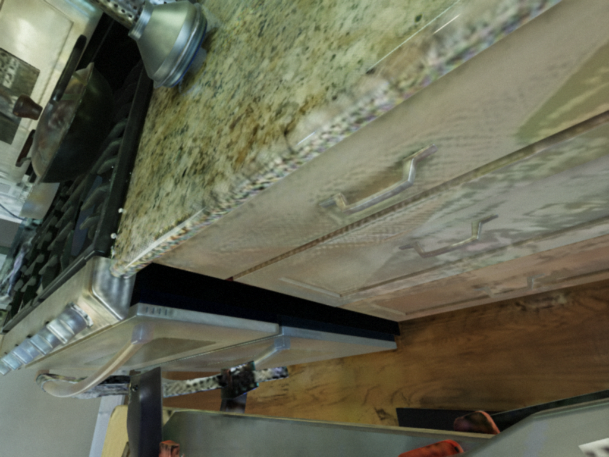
greater camera distance (the surface at (x=210, y=320), the stove grate @ (x=67, y=228)): stove grate @ (x=67, y=228)
range to the large pan @ (x=88, y=128) (inches): 23.2
estimated depth of the oven door @ (x=165, y=336) (inches): 24.4
the drawer @ (x=595, y=250) depth estimate (inches): 21.6
the stove grate @ (x=67, y=228)–the surface at (x=385, y=213) distance (inches): 24.8
the surface at (x=23, y=70) depth value (inches): 28.0
